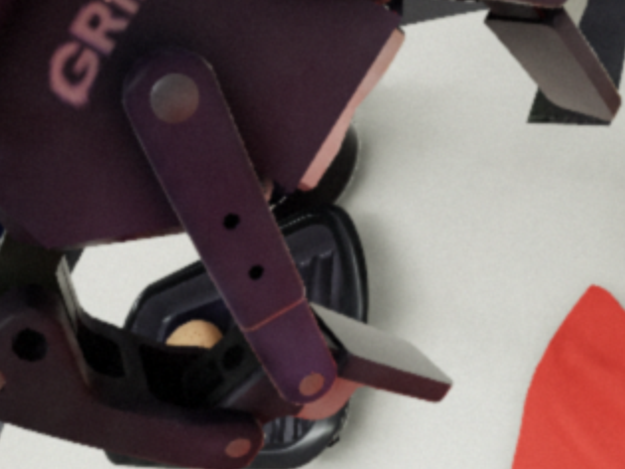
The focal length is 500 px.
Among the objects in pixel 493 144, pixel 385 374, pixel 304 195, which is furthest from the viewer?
pixel 304 195

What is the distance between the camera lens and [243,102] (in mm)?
67

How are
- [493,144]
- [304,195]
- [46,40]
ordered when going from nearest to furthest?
[46,40], [493,144], [304,195]

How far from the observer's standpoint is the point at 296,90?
0.070 meters

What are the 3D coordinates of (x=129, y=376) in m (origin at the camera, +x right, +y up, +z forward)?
(-0.033, -0.025, 0.083)

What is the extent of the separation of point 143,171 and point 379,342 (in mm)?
71

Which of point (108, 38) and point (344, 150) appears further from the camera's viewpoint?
point (344, 150)

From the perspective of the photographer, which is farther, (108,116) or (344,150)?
(344,150)

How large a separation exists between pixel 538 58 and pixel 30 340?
117 millimetres

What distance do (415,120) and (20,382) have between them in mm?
293

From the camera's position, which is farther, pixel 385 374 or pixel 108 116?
pixel 385 374

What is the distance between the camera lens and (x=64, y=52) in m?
0.054

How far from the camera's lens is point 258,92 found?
6.7cm

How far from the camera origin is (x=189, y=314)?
1.282 ft

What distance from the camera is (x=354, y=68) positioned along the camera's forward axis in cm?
7.2

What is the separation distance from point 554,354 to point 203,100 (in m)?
0.175

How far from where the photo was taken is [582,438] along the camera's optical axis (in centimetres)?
15.4

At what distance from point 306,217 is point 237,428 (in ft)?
0.694

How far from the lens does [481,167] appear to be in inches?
10.28

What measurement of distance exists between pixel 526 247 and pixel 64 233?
205 mm

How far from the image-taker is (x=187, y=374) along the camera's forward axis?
0.101 m

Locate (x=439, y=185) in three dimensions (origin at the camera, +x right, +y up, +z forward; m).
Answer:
(0.072, 0.027, 0.277)

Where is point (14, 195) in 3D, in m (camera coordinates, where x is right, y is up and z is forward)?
(-0.039, 0.005, 0.058)
